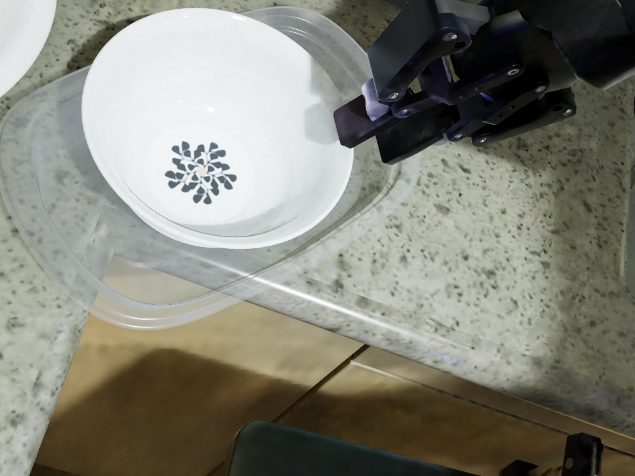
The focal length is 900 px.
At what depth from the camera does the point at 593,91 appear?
26.88 inches

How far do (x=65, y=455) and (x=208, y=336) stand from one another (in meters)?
0.51

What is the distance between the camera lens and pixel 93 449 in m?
1.02

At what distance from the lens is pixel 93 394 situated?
33.14 inches

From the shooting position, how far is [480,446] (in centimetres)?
73.6

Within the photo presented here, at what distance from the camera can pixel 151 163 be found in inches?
20.47

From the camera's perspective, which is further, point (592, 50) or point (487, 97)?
point (487, 97)

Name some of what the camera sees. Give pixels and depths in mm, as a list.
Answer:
- bowl [165,107]: 531 mm

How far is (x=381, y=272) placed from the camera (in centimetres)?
55.2

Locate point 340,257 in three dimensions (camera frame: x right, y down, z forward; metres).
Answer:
(0.014, 0.012, 0.547)

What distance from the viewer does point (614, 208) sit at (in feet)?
2.10

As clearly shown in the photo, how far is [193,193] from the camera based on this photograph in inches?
20.51

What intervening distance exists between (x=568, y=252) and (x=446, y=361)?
12.7 cm

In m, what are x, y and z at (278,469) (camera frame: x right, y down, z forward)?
(-0.021, 0.125, 0.486)

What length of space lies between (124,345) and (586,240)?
360 mm

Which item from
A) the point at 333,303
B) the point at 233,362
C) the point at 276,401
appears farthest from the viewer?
the point at 276,401

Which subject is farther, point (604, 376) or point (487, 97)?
point (604, 376)

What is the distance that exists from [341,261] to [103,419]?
458mm
